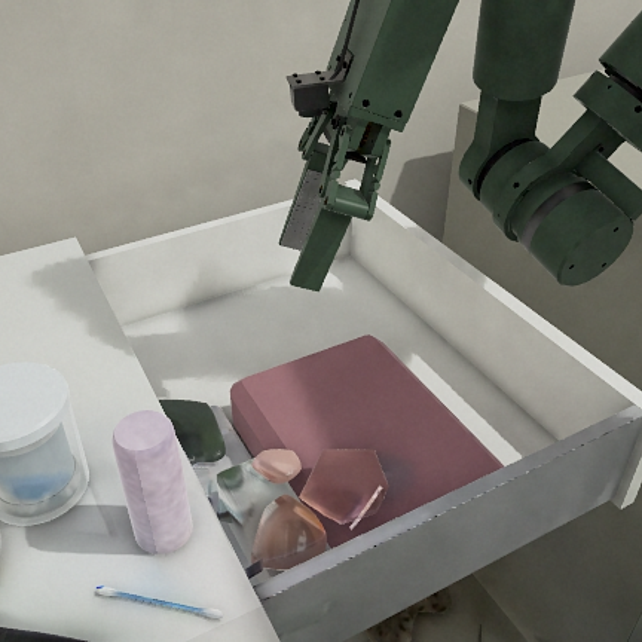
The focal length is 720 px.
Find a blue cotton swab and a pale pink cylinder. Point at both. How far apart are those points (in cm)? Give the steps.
Blue cotton swab: at (219, 614), depth ≈ 42.8 cm
Pale pink cylinder: at (150, 495), depth ≈ 43.1 cm
Offset across the image ≈ 8.1 cm
Depth offset = 43.1 − 42.8 = 0.3 cm
Straight-line distance = √(offset across the image² + depth offset²) = √(8.1² + 0.3²) = 8.1 cm
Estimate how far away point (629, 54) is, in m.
0.513
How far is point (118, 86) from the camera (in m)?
0.743
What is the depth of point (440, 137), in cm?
101.1
